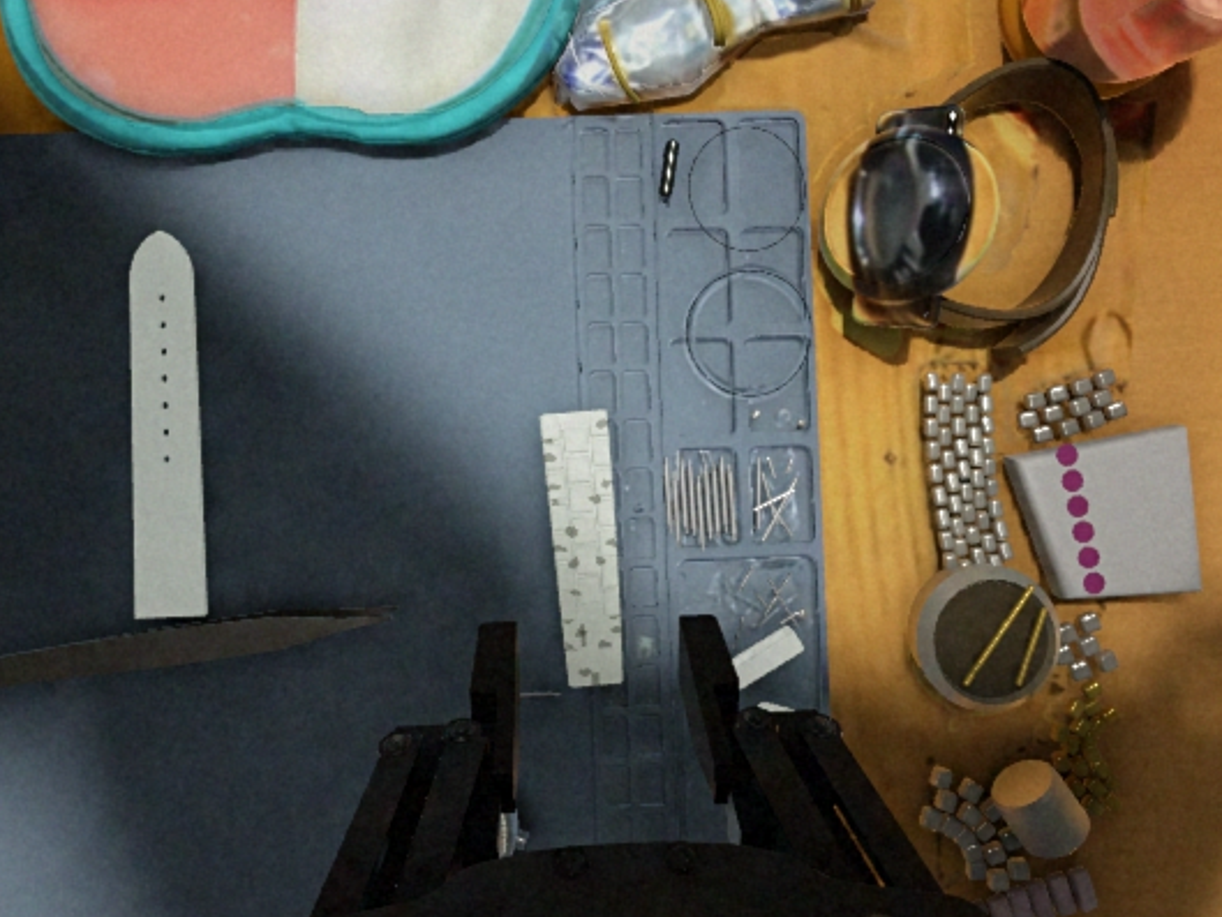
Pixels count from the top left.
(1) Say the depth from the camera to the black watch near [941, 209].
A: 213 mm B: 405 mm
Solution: A
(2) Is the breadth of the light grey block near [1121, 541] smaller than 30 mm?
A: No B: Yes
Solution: A
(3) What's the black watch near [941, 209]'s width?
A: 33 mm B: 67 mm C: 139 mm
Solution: B
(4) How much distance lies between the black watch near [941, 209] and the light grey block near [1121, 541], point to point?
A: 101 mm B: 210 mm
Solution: A
